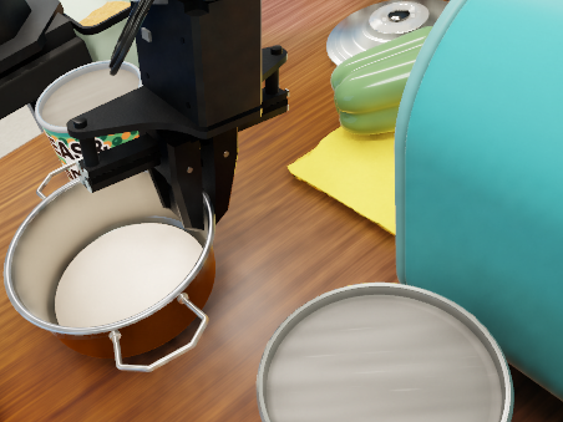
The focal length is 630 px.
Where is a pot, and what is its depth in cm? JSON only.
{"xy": [87, 250], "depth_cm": 32.9}
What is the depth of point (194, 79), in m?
0.22
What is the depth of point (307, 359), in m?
0.18
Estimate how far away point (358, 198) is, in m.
0.32
